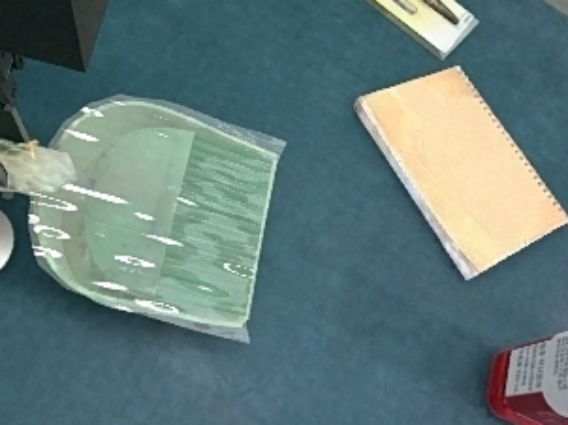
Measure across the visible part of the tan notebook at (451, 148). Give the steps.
Actual span ≈ 20.5 cm
Edges: (408, 82), (518, 249)
Span in pixels = √((518 - 408)² + (249 - 82)²) = 200 px
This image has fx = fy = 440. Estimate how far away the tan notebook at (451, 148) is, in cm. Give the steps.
Distance = focal length × actual span / span in pixels = 440 × 20.5 / 200 = 45.1 cm
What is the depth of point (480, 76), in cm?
52.0
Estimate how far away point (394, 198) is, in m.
0.42
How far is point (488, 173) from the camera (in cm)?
44.8
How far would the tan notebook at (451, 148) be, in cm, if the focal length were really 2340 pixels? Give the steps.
Distance = focal length × actual span / span in pixels = 2340 × 20.5 / 200 = 239.8 cm
